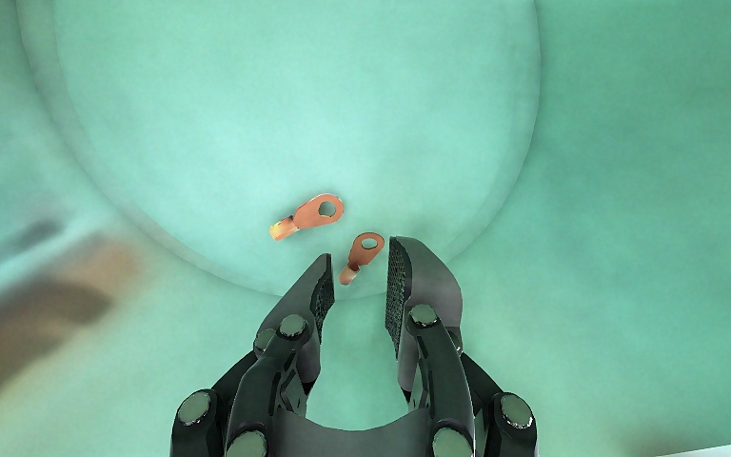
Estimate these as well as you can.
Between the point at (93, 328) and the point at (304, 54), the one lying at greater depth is the point at (93, 328).
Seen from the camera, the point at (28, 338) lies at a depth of 10.2 cm.
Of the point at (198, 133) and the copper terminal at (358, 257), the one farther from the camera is the copper terminal at (358, 257).
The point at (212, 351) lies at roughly 14.4 cm from the camera.
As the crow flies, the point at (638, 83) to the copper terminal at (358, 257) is 12.3 cm.
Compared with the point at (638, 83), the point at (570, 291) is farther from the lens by 3.2 cm.
